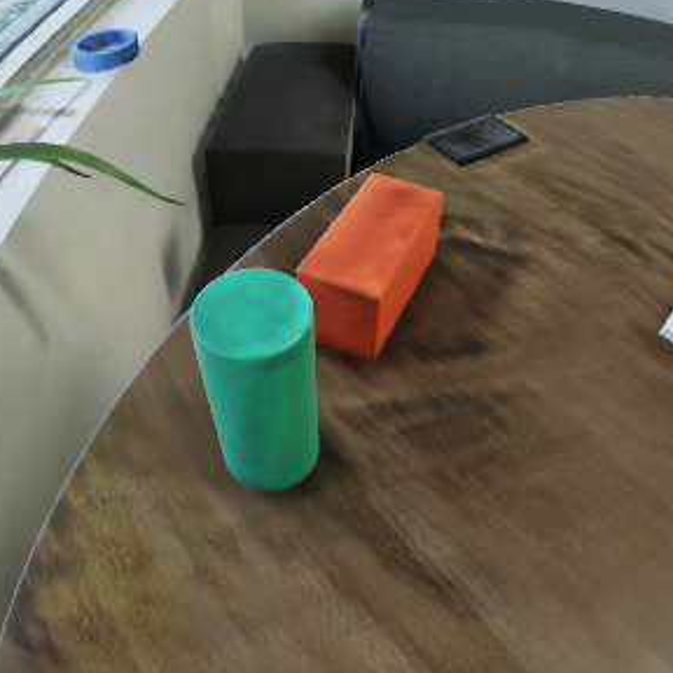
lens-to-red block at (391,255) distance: 20.2 cm
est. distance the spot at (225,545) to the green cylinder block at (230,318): 6.9 cm
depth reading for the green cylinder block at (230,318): 14.3 cm
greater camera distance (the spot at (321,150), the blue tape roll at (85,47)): the spot at (321,150)
